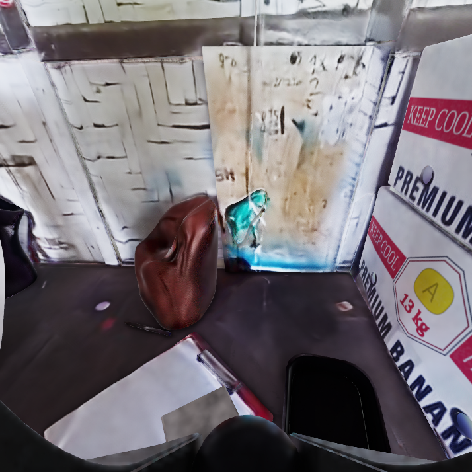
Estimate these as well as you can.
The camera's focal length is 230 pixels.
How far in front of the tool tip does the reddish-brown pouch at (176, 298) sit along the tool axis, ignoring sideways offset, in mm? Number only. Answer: 383
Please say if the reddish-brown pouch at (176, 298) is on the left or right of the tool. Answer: left
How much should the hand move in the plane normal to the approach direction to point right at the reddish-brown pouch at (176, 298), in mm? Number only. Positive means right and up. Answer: (-125, -77)
